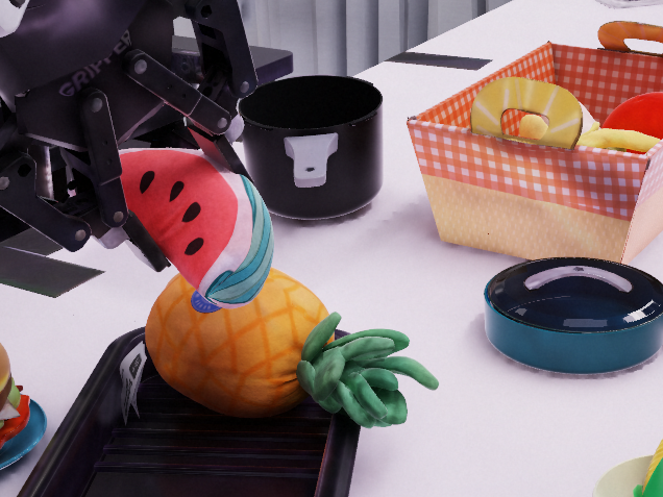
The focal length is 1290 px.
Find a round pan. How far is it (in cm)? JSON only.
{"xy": [555, 291], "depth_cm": 78.6}
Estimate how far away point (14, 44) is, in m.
0.49
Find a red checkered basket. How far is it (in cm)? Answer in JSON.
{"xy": [612, 222], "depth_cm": 86.5}
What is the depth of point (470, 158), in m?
0.90
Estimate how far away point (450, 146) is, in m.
0.90
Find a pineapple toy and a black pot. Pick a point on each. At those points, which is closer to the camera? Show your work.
Pineapple toy: at (293, 344), depth ≈ 67.9 cm
Black pot: at (293, 132), depth ≈ 95.6 cm
Comparison: 67.9 < 95.6
Answer: pineapple toy
